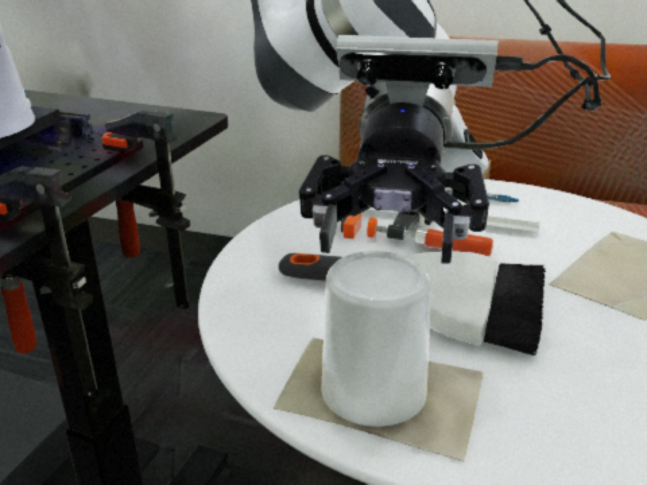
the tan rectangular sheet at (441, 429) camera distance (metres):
0.56
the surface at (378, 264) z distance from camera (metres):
0.56
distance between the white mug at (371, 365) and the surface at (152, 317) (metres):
1.57
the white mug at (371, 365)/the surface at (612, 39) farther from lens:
surface at (612, 39)
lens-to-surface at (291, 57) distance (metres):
0.67
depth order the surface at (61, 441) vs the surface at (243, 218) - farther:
surface at (243, 218)
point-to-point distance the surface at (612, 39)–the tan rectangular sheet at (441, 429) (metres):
1.42
